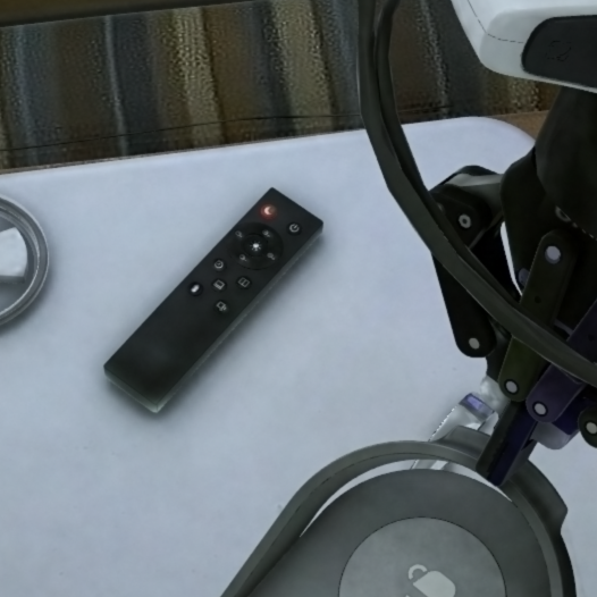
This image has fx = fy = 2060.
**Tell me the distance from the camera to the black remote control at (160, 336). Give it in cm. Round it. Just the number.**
114

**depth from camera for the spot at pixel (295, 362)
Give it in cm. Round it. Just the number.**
115

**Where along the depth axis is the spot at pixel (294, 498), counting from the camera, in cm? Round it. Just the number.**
74

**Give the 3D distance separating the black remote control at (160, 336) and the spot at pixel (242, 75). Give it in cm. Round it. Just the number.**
24

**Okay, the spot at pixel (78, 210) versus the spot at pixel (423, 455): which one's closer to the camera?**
spot at pixel (423, 455)

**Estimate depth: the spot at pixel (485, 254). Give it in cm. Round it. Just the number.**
69

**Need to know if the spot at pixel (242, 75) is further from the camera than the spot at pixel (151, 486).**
Yes

